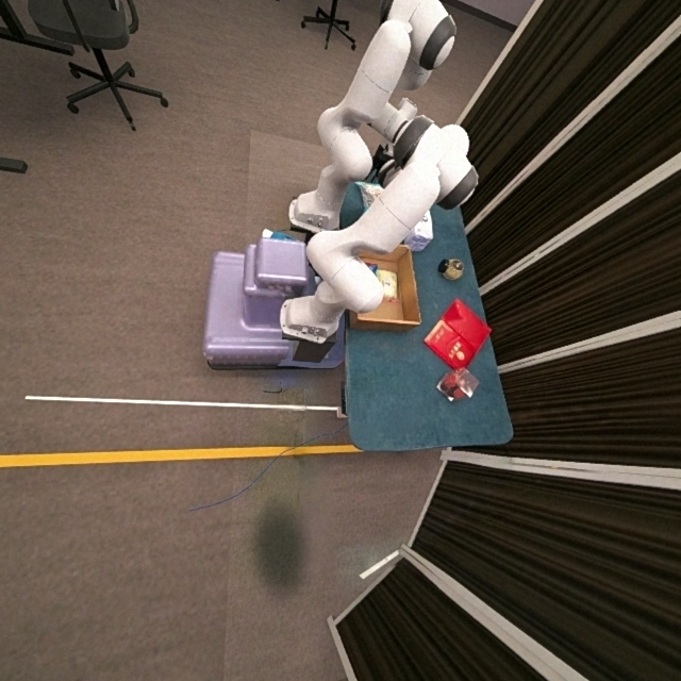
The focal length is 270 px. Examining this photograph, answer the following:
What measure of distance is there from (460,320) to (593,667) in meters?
1.08

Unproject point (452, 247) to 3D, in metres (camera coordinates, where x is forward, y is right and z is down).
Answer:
(1.393, 0.583, -0.483)

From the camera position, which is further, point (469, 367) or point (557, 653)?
point (469, 367)

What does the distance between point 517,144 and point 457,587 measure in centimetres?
213.1

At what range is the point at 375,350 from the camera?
3.521ft

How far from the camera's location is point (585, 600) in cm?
77.1

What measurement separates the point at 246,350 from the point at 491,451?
1373 mm

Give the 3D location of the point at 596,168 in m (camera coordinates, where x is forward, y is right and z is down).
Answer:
(1.146, 1.093, -0.734)

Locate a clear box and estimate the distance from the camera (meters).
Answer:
[464,385], 1.002 meters

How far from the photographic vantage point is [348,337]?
1.06 meters

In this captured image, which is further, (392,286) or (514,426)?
(514,426)

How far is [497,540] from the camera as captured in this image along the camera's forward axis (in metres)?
1.10

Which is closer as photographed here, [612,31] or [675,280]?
[675,280]

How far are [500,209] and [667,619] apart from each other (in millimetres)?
1785

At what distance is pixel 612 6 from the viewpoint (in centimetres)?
99.4

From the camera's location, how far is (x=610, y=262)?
109.5 centimetres

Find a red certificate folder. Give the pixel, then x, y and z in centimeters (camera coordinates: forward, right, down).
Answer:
(445, 341), at (117.4, 45.8, 0.2)

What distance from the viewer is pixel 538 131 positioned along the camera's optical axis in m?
1.34

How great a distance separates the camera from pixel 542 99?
1256mm
